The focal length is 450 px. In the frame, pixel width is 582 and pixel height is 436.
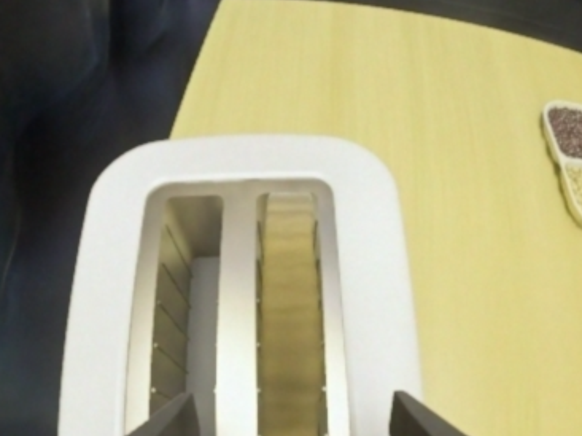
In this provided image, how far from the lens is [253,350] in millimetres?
159

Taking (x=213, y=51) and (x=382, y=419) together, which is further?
(x=213, y=51)

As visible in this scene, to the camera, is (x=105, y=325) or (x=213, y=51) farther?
(x=213, y=51)

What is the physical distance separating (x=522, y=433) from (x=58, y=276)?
746 mm

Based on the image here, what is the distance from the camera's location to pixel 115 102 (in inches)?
26.21

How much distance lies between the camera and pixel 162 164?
0.649 feet

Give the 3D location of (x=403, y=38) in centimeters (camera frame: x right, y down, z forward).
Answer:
(12.8, -21.3, 49.7)

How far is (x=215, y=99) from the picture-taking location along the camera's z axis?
44.3 centimetres

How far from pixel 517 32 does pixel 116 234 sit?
2.787ft

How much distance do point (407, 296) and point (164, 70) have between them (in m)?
0.671

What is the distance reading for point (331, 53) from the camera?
47.9 centimetres

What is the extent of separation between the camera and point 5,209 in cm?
51.6

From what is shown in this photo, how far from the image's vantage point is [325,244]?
0.594 ft

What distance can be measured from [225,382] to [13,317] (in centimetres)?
63.5

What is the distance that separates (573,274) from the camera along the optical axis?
0.349 meters

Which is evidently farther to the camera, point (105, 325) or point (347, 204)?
point (347, 204)

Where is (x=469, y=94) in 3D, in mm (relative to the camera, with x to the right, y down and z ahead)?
(190, -137, 453)
